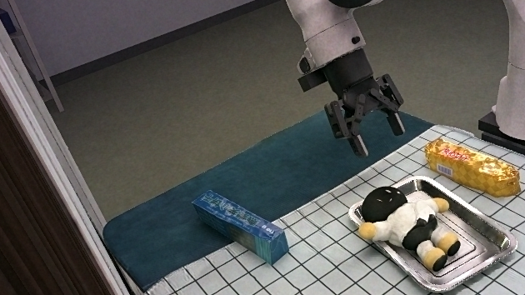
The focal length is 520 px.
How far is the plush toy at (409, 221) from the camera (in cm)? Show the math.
Real size ~ 16.3 cm
Edge pixels: (364, 200), (460, 245)
Size in pixels = sqrt((460 - 364)**2 + (245 - 200)**2) = 106 px
Distance from the camera = focal length * real size / size in pixels = 520 * 16.3 / 106 = 80.0 cm
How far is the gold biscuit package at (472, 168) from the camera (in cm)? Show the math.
Real size ~ 18.2 cm
Edge pixels: (425, 150), (519, 187)
Size in pixels = sqrt((519 - 425)**2 + (187 - 150)**2) = 101 px
Distance from the camera = focal length * real size / size in pixels = 520 * 18.2 / 101 = 93.7 cm
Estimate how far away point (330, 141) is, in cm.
114.7
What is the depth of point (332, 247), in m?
0.860
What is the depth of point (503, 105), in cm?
103.8
